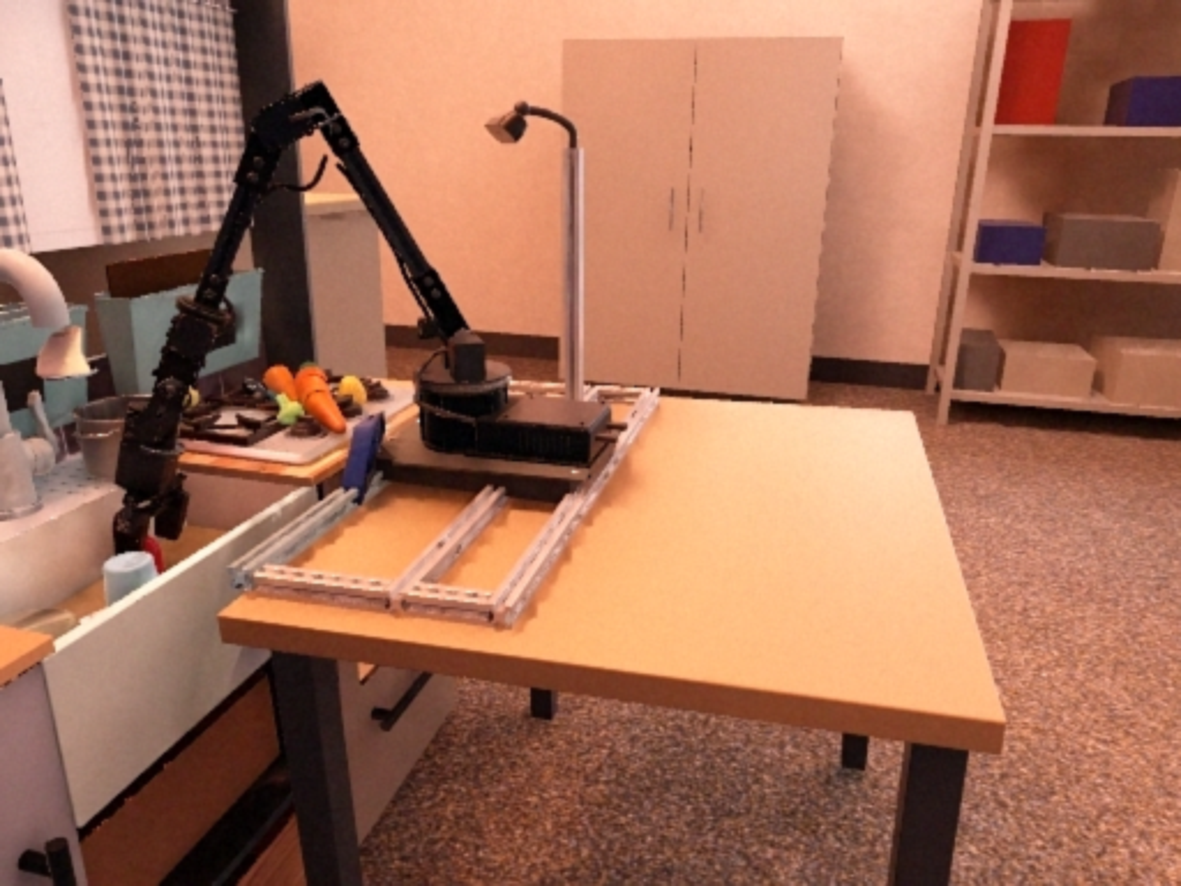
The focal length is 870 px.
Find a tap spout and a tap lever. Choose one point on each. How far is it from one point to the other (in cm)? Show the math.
Tap spout: pixel (51, 365), depth ~ 69.4 cm
Tap lever: pixel (42, 446), depth ~ 81.1 cm
Offset across the image ~ 10.4 cm
Depth offset = 81.1 - 69.4 = 11.7 cm
Distance = sqrt(offset across the image**2 + depth offset**2) = sqrt(10.4**2 + 11.7**2) = 15.7 cm
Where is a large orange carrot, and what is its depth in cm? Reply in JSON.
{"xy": [305, 381], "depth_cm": 103.7}
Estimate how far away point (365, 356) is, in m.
1.820
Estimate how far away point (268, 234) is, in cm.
119.4
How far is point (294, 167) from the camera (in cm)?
115.4
